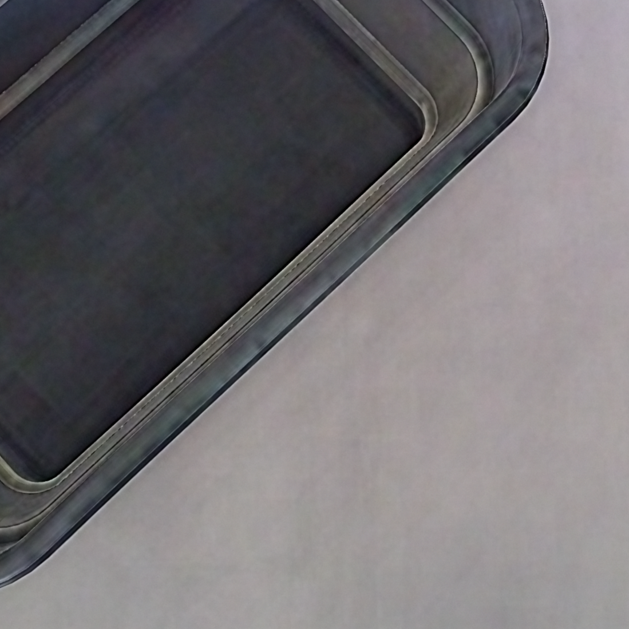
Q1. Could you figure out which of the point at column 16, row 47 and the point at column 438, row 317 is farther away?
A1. The point at column 438, row 317.

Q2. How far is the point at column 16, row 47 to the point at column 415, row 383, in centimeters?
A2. About 13.3 cm.

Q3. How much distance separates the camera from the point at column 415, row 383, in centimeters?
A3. About 20.1 cm.

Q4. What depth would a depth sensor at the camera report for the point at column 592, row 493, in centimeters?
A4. About 20.1 cm.

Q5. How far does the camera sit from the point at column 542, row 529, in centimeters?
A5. About 19.9 cm.

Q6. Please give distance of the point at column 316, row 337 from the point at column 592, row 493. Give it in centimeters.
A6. About 8.6 cm.

